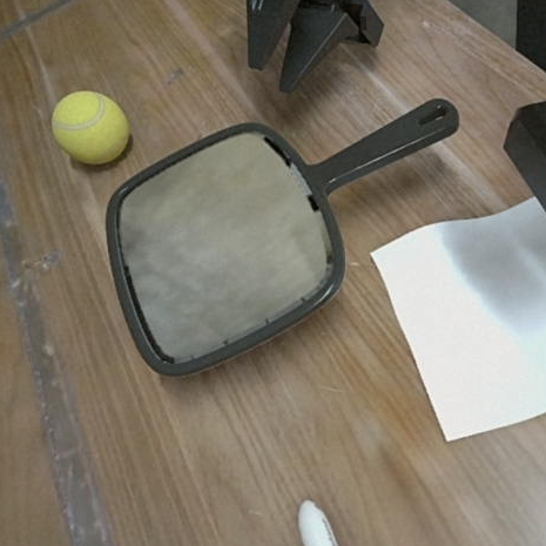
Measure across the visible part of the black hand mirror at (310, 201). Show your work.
Real size: about 25.6 cm
Endpoints: (118, 297), (459, 127)
Size in pixels = sqrt((459 - 118)^2 + (297 - 127)^2) = 381 px
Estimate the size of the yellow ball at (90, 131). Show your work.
Real size: about 6.3 cm
Endpoints: (90, 91), (90, 163)
Size in pixels = 163 - 91 = 72 px
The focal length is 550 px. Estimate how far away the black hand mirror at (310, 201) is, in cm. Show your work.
Depth = focal length * real size / size in pixels = 550 * 25.6 / 381 = 37.0 cm
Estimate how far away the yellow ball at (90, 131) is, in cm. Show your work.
Depth = focal length * real size / size in pixels = 550 * 6.3 / 72 = 48.1 cm
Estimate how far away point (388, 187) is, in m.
0.44
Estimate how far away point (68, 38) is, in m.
0.66
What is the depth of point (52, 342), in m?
0.44
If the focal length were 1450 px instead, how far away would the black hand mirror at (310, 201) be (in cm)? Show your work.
Depth = focal length * real size / size in pixels = 1450 * 25.6 / 381 = 97.4 cm
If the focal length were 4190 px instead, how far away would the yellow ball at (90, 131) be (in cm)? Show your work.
Depth = focal length * real size / size in pixels = 4190 * 6.3 / 72 = 366.6 cm
